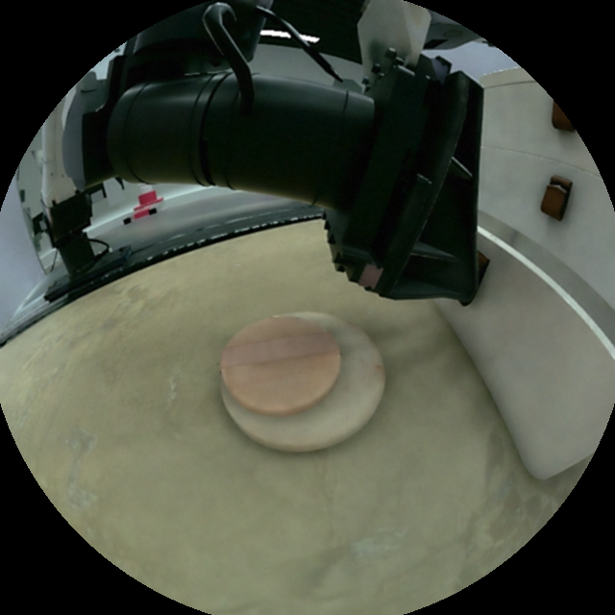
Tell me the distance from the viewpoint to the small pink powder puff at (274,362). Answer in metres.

0.103 m

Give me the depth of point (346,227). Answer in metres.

0.069 m

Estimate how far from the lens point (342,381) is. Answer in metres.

0.103 m

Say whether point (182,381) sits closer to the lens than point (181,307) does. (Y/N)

Y

